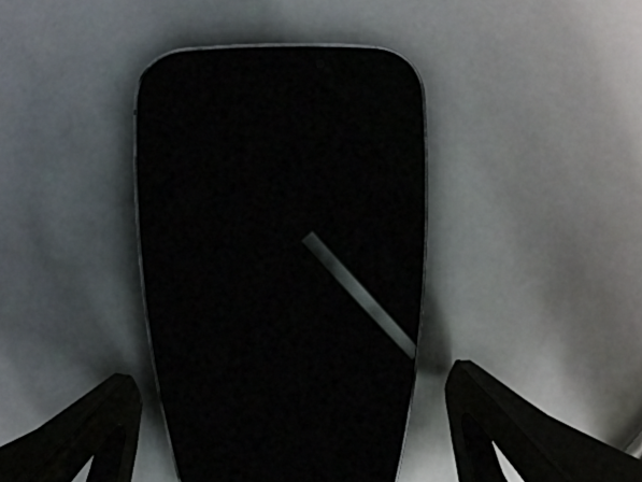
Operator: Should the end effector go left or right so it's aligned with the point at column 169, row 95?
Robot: left
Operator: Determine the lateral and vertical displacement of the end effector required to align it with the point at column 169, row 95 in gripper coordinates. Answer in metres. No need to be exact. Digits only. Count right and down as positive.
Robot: -0.03, -0.08
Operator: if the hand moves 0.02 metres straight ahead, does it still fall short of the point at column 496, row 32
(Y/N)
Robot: Y
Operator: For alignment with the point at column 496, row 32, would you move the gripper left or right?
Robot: right
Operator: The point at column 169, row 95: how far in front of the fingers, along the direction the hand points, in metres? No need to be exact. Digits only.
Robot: 0.02
